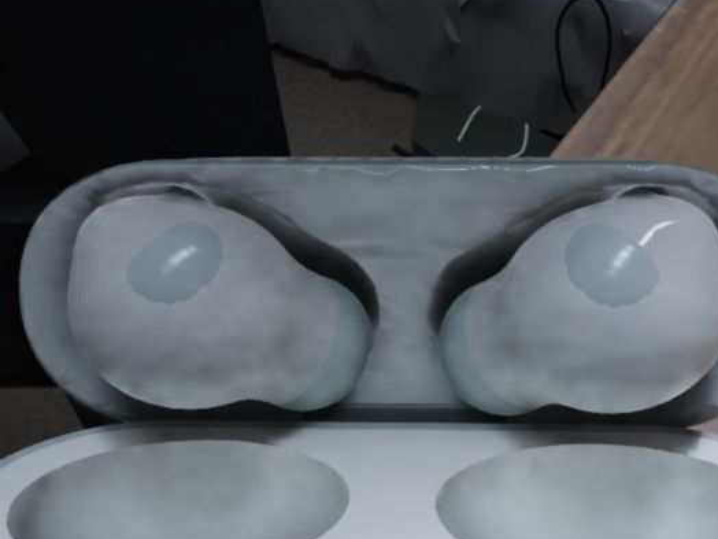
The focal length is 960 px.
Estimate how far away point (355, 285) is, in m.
0.08
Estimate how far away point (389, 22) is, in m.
1.54
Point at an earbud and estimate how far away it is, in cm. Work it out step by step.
Position in the image: (304, 339)
Edge pixels: (72, 250), (353, 386)
Size in the image = sqrt((353 - 72)^2 + (386 - 250)^2) = 312 px
True size: about 2.3 cm
Distance = focal length * true size / size in the image = 960 * 2.3 / 312 = 7.1 cm
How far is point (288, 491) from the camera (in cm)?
7.3
